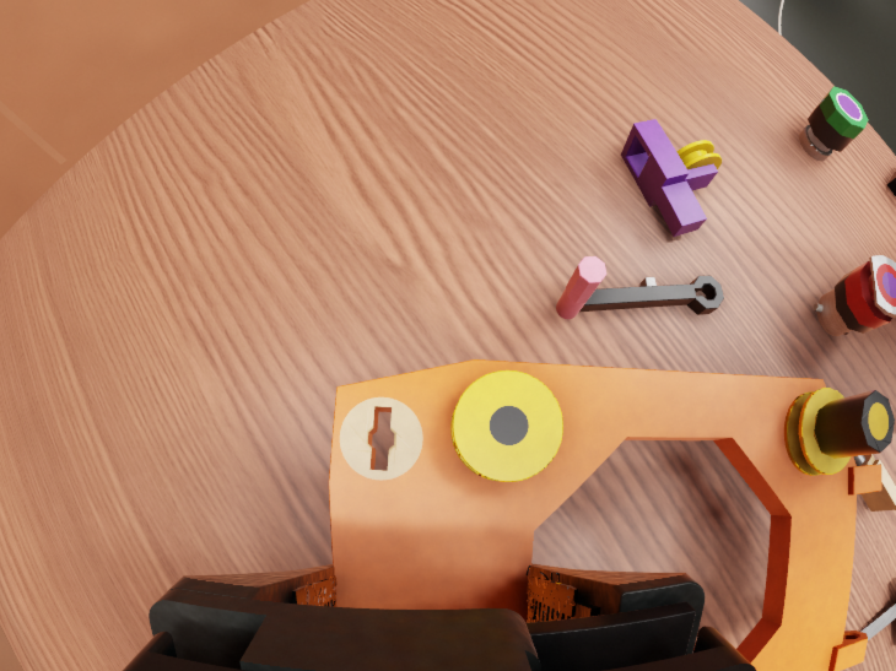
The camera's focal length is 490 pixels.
**Estimate the left/right move needed to align the gripper with the green black octagonal cylinder at 829,118. Answer in a sentence.**
The lateral move that lines the hand up with the green black octagonal cylinder at 829,118 is 26.8 centimeters to the right.

**Shift the hand to face the purple branching block: how much over and up or down? Answer in a sentence.**
To face the purple branching block head-on, the hand should translate 12.9 centimeters to the right and 17.6 centimeters up.

**You're looking through the wrist camera. How would you move to aim straight at the red cylinder at 876,296? Answer in a sentence.**
Depth aside, aligning with the red cylinder at 876,296 needs a move of 23.5 centimeters to the right and 10.8 centimeters up.

**What's the left-right separation from the fingertips to the lever? Answer in a sentence.**
The off-center distance of the lever from the gripper centerline is 6.6 centimeters to the right.

**In the wrist-mounted camera's frame, is an up or a down shift needed to point at the green black octagonal cylinder at 829,118? Answer in a sentence.**
Pointing the TCP at the green black octagonal cylinder at 829,118 means moving it in the image up.

